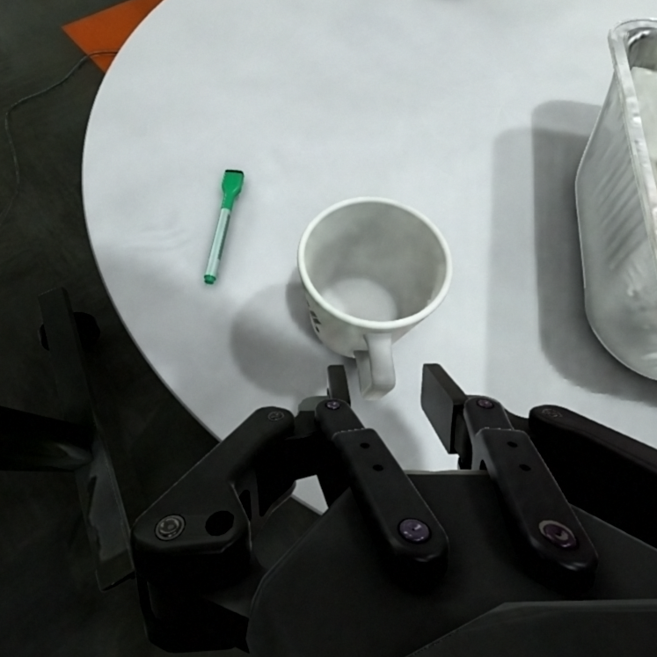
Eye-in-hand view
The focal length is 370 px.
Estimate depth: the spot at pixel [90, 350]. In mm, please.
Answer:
1030mm, roughly.
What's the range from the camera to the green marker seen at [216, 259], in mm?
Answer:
The green marker seen at [216, 259] sits about 313mm away.
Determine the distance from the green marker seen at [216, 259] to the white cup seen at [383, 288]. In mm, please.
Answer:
Roughly 144mm.
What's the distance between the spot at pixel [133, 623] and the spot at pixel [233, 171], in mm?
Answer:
Roughly 986mm.
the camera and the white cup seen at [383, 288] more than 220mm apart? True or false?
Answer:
true
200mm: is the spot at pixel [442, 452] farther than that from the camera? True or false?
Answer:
true
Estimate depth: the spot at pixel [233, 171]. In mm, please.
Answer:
Looks like 349mm.
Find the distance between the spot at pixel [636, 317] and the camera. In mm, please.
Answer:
I'd say 259mm.
